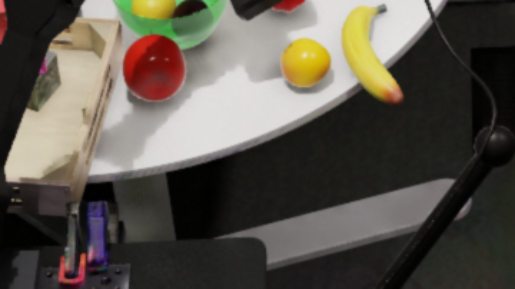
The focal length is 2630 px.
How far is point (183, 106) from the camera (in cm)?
315.8
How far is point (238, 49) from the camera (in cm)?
322.9
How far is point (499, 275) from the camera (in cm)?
392.4
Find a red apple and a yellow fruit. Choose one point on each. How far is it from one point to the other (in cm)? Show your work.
Red apple: pixel (143, 63), depth ≈ 312.0 cm
Yellow fruit: pixel (295, 66), depth ≈ 313.8 cm
Difference in the image plane ≈ 18.0 cm
Depth difference = 313.8 − 312.0 = 1.8 cm
Distance = √(difference in the image plane² + depth difference²) = √(18.0² + 1.8²) = 18.1 cm
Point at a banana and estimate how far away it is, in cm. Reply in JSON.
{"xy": [351, 36], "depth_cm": 318.2}
